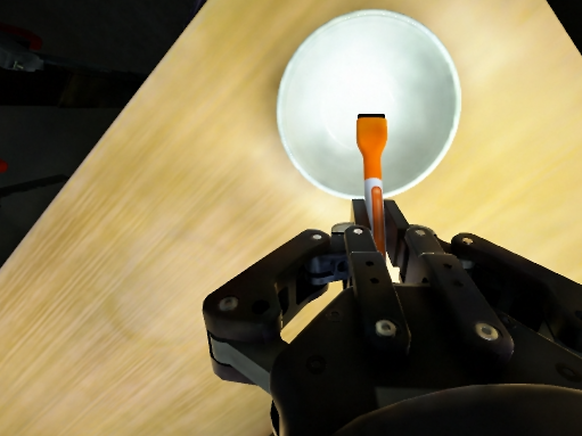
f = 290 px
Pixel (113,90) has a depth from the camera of 26.5 in.
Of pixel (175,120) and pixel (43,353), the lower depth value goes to pixel (175,120).
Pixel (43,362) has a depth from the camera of 16.7 in.
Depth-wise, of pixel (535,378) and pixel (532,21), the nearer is pixel (535,378).
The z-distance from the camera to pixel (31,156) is 45.3 in.
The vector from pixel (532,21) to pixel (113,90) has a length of 30.0 in.
